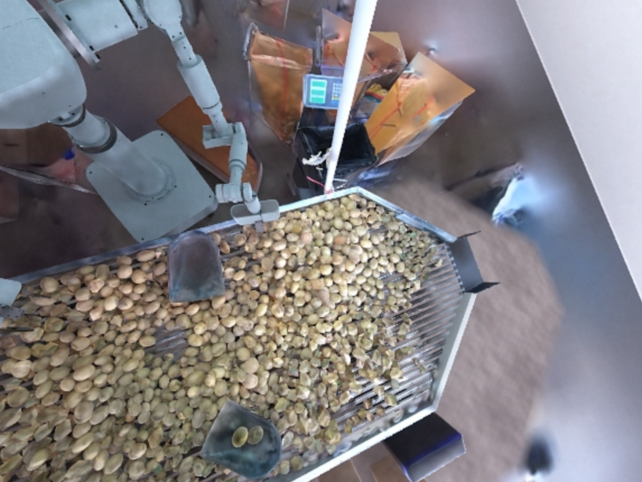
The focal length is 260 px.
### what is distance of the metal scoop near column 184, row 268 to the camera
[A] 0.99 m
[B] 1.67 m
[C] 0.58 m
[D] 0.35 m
A

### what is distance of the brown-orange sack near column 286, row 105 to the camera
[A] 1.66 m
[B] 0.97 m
A

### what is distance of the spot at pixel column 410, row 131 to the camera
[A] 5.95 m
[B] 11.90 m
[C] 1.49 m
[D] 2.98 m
C

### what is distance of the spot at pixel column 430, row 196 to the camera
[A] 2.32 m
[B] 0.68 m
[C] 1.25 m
A

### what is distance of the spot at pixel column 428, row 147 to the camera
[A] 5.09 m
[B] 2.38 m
B

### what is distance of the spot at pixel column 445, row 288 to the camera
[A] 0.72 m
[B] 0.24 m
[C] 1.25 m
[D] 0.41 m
C

